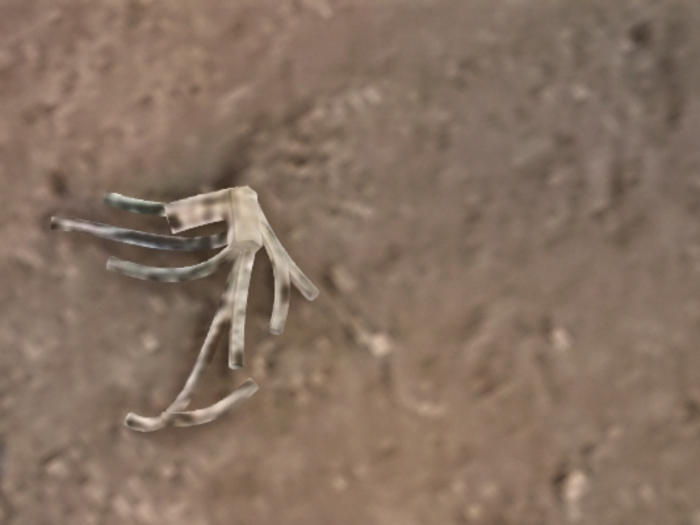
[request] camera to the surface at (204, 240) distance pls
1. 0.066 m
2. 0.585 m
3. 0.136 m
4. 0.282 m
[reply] 2
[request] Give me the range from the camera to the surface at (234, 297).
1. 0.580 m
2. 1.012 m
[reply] 1
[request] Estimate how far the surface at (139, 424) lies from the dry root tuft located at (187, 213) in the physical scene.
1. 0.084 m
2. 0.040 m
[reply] 2
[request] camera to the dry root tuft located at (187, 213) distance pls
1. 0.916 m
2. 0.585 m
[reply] 2
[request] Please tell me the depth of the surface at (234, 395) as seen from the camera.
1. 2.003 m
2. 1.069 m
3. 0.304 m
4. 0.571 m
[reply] 4
